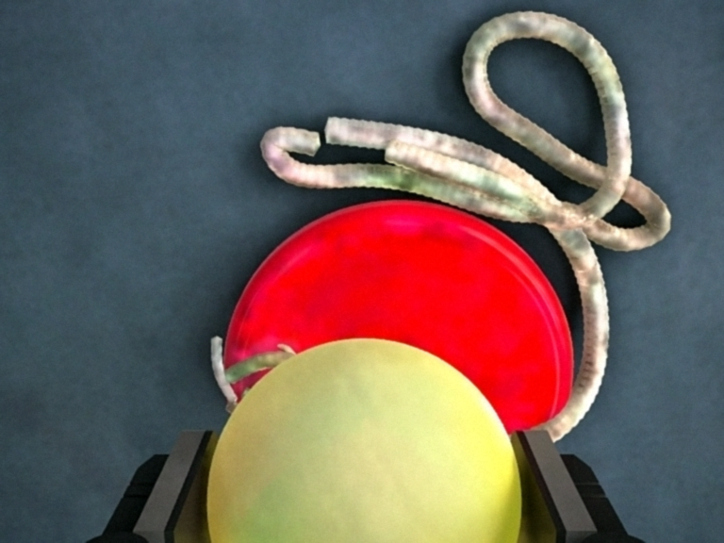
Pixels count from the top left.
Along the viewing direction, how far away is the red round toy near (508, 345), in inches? 8.0
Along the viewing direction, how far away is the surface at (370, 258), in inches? 7.7
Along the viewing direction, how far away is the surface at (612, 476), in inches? 9.3
